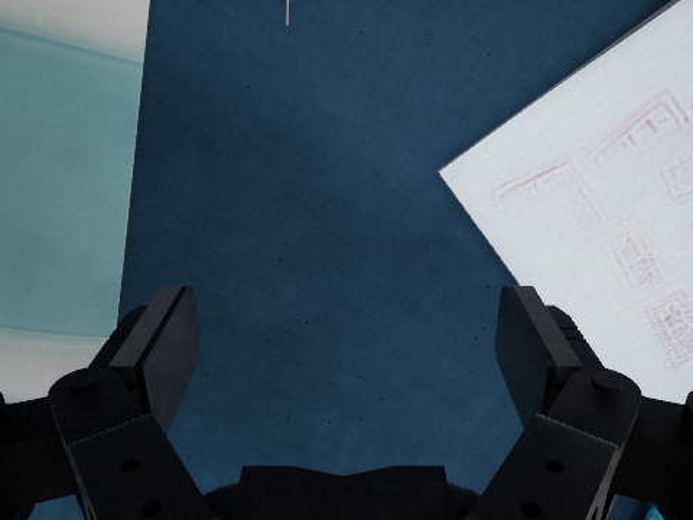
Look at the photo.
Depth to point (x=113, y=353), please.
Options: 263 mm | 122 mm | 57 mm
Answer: 122 mm
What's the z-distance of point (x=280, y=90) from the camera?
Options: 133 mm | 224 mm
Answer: 224 mm
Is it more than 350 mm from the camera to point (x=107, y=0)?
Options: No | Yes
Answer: No
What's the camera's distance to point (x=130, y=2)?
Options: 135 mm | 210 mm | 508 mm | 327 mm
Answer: 210 mm
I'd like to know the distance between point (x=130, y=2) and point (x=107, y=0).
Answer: 8 mm
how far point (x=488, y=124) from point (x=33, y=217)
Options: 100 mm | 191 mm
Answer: 191 mm
